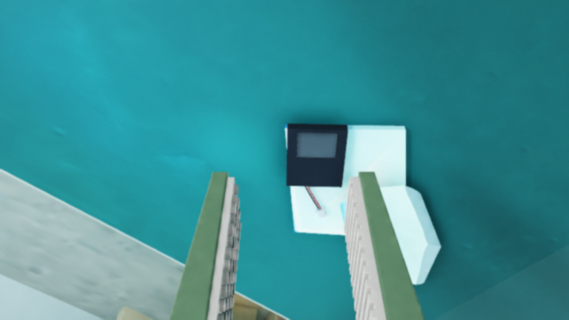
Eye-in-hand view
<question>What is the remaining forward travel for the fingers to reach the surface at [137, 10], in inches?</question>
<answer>2.4</answer>
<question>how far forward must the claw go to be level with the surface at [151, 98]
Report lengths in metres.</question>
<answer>0.061</answer>
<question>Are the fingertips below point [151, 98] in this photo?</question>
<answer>yep</answer>
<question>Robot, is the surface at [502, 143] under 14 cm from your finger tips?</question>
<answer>yep</answer>
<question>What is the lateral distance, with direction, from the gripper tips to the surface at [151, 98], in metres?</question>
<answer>left: 0.057</answer>
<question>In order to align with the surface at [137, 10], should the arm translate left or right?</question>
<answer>left</answer>
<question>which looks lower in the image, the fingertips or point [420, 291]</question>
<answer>point [420, 291]</answer>
